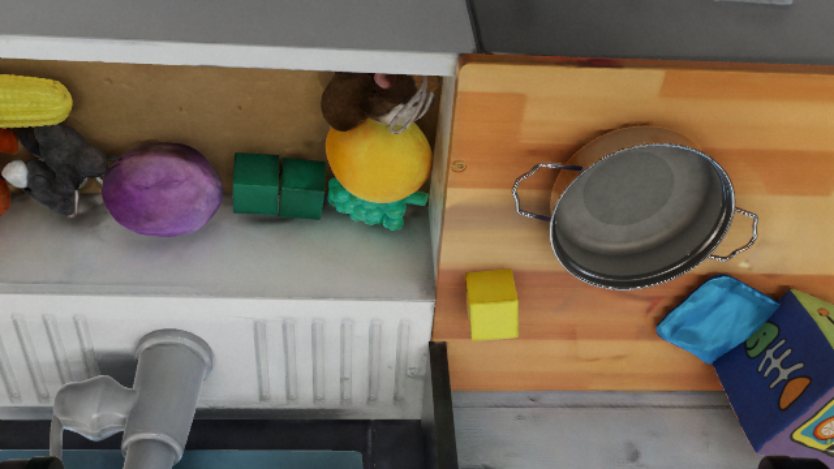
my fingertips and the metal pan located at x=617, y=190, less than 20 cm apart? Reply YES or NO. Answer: NO
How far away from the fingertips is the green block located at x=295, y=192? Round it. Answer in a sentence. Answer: The fingertips are 45 cm from the green block located at x=295, y=192.
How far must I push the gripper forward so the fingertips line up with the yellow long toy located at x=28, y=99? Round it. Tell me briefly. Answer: Around 36 cm to go.
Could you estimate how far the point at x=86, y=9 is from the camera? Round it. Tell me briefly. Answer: 44 cm or so.
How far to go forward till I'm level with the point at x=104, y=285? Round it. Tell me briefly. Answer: Approximately 32 cm.
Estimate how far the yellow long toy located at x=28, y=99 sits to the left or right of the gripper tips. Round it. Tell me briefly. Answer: 23 cm left or so.
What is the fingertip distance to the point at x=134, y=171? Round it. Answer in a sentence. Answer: That's about 44 cm.
